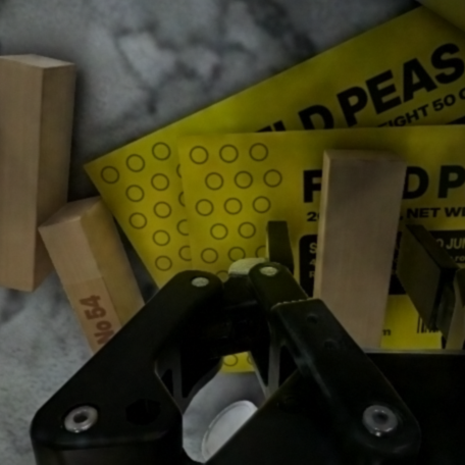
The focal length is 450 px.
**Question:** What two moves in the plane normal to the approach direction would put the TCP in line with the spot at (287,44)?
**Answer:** You'd go 2.1cm left and 7.0cm up.

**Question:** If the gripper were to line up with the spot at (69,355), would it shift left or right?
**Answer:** Left for the spot at (69,355).

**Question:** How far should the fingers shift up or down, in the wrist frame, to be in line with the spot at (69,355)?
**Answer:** Jog 5.5cm down.

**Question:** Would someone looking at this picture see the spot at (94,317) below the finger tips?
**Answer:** Yes.

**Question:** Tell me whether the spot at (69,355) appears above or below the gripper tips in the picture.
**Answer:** In the picture, the spot at (69,355) is below the gripper tips.

